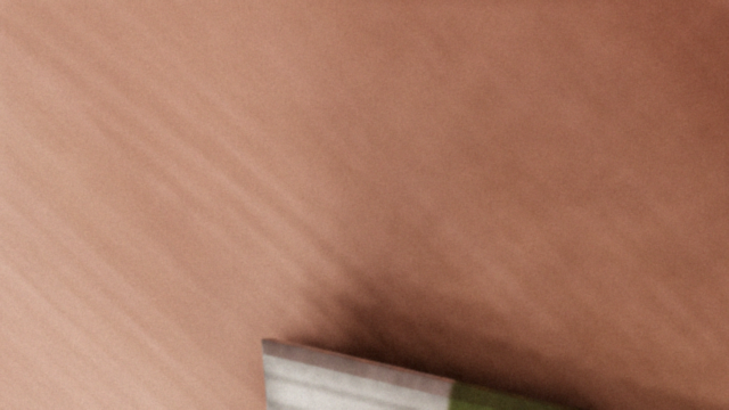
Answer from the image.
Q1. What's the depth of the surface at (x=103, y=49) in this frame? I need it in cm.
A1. 14.0

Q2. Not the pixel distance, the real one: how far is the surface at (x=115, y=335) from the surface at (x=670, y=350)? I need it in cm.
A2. 11.1

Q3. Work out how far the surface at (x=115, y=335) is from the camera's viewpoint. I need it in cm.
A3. 18.0

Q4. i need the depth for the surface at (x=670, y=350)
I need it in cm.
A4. 12.7

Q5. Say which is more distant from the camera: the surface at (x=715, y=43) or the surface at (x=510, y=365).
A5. surface at (x=510, y=365)

